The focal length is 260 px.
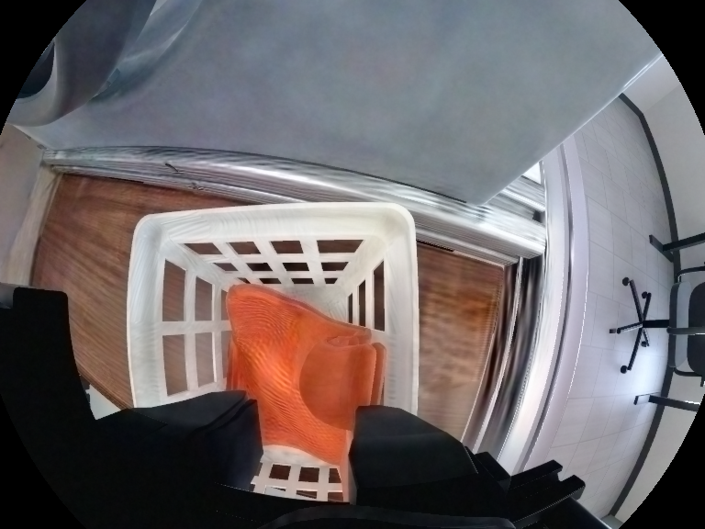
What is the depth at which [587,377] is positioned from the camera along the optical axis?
3.098 feet

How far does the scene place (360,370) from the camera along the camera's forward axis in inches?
2.49

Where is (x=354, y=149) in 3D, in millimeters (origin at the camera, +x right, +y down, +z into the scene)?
(1, -41, 87)

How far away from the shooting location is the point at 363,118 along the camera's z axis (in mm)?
69

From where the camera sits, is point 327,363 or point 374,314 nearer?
point 327,363

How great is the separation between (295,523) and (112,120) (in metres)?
0.17

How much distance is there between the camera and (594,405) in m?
0.91

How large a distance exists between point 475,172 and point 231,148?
4.04 inches

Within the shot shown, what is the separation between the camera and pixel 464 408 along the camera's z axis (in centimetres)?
12.5

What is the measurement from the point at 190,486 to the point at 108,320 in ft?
0.61

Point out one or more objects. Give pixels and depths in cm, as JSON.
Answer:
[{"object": "white basket", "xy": [396, 239], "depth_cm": 8.3}]

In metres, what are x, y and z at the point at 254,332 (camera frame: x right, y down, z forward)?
(-0.046, 0.032, 0.113)

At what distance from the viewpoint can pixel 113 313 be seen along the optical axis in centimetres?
12.7

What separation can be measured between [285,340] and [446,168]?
0.336 feet

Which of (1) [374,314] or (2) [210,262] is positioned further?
(1) [374,314]

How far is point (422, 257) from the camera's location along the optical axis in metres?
0.14

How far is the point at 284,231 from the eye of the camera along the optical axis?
8.2 cm

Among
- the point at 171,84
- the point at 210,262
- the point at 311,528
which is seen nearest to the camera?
the point at 311,528
